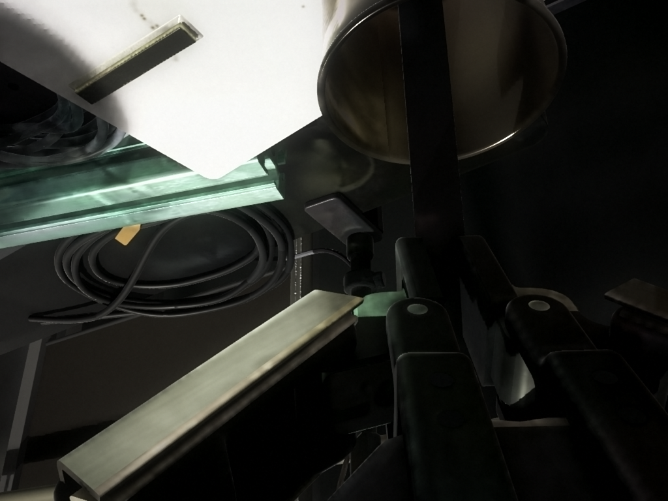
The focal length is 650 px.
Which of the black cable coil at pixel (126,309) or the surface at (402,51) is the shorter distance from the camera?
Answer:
The surface at (402,51).
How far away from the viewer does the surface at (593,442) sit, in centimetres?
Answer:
About 8.6 centimetres.
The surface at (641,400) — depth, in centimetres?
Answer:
About 9.1 centimetres.
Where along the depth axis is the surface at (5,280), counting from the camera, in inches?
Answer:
About 21.8 inches.
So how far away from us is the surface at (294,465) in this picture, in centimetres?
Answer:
About 11.9 centimetres.
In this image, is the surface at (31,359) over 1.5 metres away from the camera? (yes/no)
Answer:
Yes.
